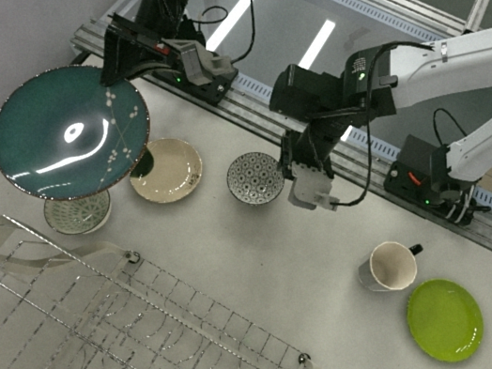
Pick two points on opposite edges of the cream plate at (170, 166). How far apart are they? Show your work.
Physical size ≈ 14.7 cm
Edge pixels: (150, 199), (185, 142)
Apparent size = √((185 - 150)² + (199 - 142)²) = 67 px
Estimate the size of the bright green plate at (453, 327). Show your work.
Physical size ≈ 15.3 cm
Edge pixels: (445, 278), (445, 361)
Apparent size = 361 - 278 = 83 px
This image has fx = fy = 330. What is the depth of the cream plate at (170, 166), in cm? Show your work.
Depth = focal length × physical size / apparent size = 330 × 14.7 / 67 = 72.4 cm
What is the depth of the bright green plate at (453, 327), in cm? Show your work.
Depth = focal length × physical size / apparent size = 330 × 15.3 / 83 = 60.8 cm
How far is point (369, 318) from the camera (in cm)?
64.9
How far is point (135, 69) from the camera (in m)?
0.482
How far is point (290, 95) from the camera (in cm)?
44.6
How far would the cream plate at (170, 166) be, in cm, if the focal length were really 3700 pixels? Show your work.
Depth = focal length × physical size / apparent size = 3700 × 14.7 / 67 = 811.8 cm
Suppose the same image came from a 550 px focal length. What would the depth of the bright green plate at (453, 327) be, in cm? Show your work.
Depth = focal length × physical size / apparent size = 550 × 15.3 / 83 = 101.4 cm
